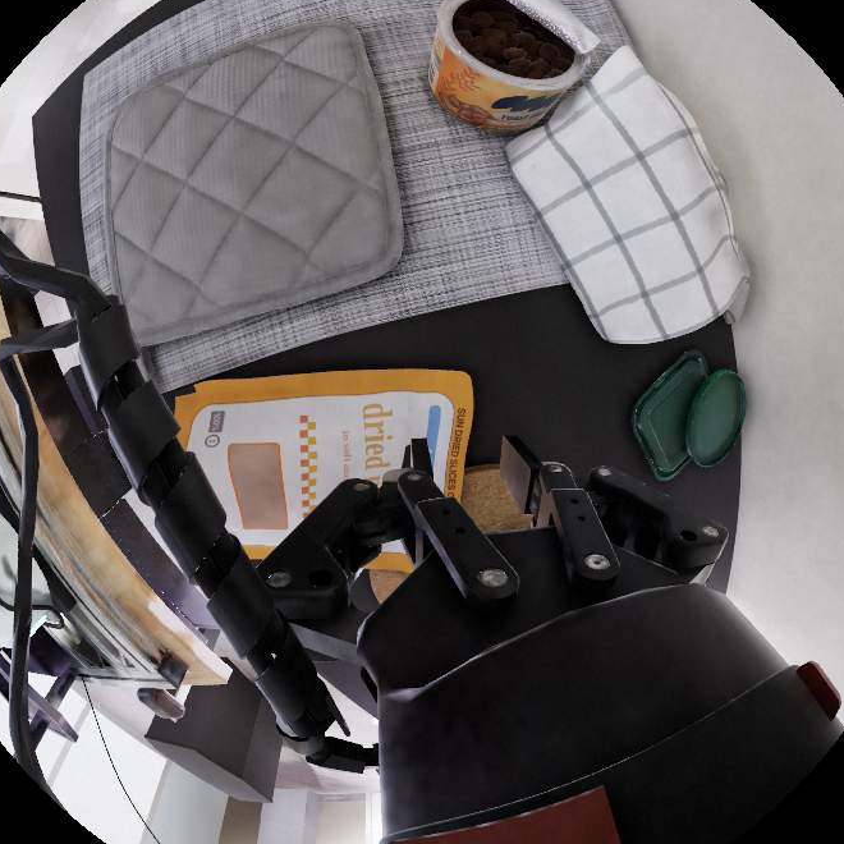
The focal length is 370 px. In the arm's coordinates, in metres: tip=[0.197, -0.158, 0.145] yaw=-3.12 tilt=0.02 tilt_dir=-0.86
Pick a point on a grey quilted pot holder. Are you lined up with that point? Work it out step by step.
Grey quilted pot holder: at (273, 193)
Spot straight below the gripper: (447, 418)
Error right in the picture ≈ -0.105 m
Error up in the picture ≈ 0.141 m
Picture right, in the arm's axes = (cos(yaw), sin(yaw)) = (cos(-3.12), sin(-3.12)) = (-1.000, -0.022)
Picture up, in the arm's axes = (-sin(yaw), cos(yaw)) = (0.022, -1.000)
Move = error right × picture right + error up × picture up = -0.105 × (-1.000, -0.022) + 0.141 × (0.022, -1.000) = (0.108, -0.139) m
New position = tip + move = (0.197, -0.158) + (0.108, -0.139) = (0.305, -0.297) m
Length of the move = √(0.108² + (-0.139)²) = 0.176 m
Lined up (within 0.02 m)? 0.176 ≥ 0.02, so no
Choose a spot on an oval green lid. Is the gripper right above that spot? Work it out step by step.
Oval green lid: at (707, 446)
Spot straight below the gripper: (447, 418)
Error right in the picture ≈ 0.235 m
Error up in the picture ≈ -0.031 m
Picture right, in the arm's axes = (cos(yaw), sin(yaw)) = (cos(-3.12), sin(-3.12)) = (-1.000, -0.022)
Picture up, in the arm's axes = (-sin(yaw), cos(yaw)) = (0.022, -1.000)
Move = error right × picture right + error up × picture up = 0.235 × (-1.000, -0.022) + (-0.031) × (0.022, -1.000) = (-0.236, 0.026) m
New position = tip + move = (0.197, -0.158) + (-0.236, 0.026) = (-0.039, -0.132) m
Length of the move = √((-0.236)² + 0.026²) = 0.237 m
Lined up (within 0.02 m)? 0.237 ≥ 0.02, so no
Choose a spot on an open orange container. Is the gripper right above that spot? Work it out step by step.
Open orange container: at (508, 102)
Spot straight below the gripper: (447, 418)
Error right in the picture ≈ 0.027 m
Error up in the picture ≈ 0.188 m
Picture right, in the arm's axes = (cos(yaw), sin(yaw)) = (cos(-3.12), sin(-3.12)) = (-1.000, -0.022)
Picture up, in the arm's axes = (-sin(yaw), cos(yaw)) = (0.022, -1.000)
Move = error right × picture right + error up × picture up = 0.027 × (-1.000, -0.022) + 0.188 × (0.022, -1.000) = (-0.023, -0.189) m
New position = tip + move = (0.197, -0.158) + (-0.023, -0.189) = (0.174, -0.347) m
Length of the move = √((-0.023)² + (-0.189)²) = 0.190 m
Lined up (within 0.02 m)? 0.190 ≥ 0.02, so no
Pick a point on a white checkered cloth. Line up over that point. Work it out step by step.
White checkered cloth: at (617, 218)
Spot straight below the gripper: (447, 418)
Error right in the picture ≈ 0.093 m
Error up in the picture ≈ 0.128 m
Picture right, in the arm's axes = (cos(yaw), sin(yaw)) = (cos(-3.12), sin(-3.12)) = (-1.000, -0.022)
Picture up, in the arm's axes = (-sin(yaw), cos(yaw)) = (0.022, -1.000)
Move = error right × picture right + error up × picture up = 0.093 × (-1.000, -0.022) + 0.128 × (0.022, -1.000) = (-0.090, -0.130) m
New position = tip + move = (0.197, -0.158) + (-0.090, -0.130) = (0.107, -0.288) m
Length of the move = √((-0.090)² + (-0.130)²) = 0.158 m
Lined up already (within 0.02 m)? 0.158 ≥ 0.02, so no
